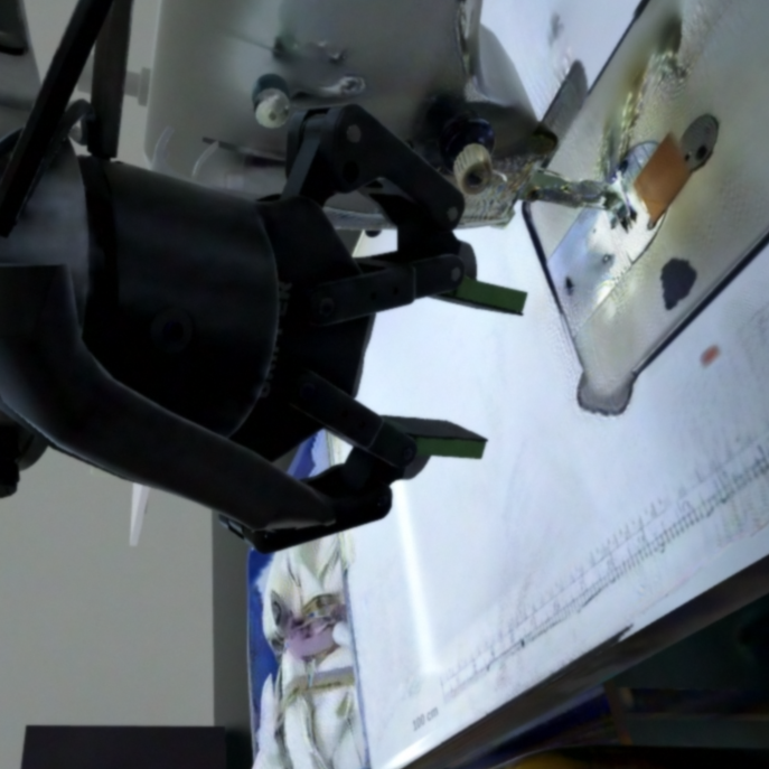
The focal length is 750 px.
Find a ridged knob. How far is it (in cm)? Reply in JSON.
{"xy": [468, 165], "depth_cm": 30.8}
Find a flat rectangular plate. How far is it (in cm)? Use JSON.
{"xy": [583, 252], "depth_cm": 44.2}
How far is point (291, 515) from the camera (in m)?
0.167
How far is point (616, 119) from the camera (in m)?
0.425
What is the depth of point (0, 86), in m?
0.162
